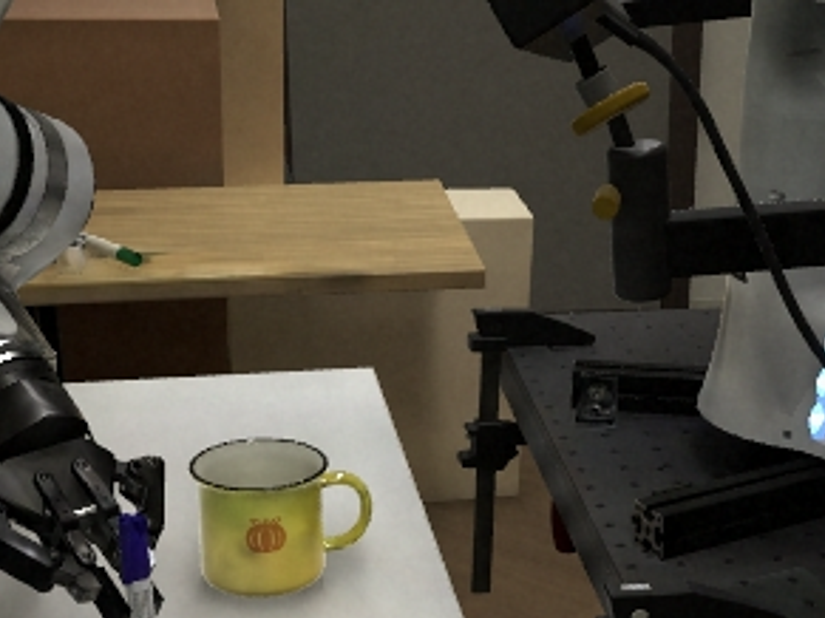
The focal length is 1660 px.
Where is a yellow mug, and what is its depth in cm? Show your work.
Pixel: (256, 491)
Endpoints: (198, 518), (371, 518)
Size in pixels = 371 − 198 = 173 px
Physical size ≈ 12.3 cm
Distance = focal length × physical size ÷ size in pixels = 1660 × 12.3 ÷ 173 = 118.0 cm
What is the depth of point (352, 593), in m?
1.170
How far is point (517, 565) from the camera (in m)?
2.859
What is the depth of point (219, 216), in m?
2.449
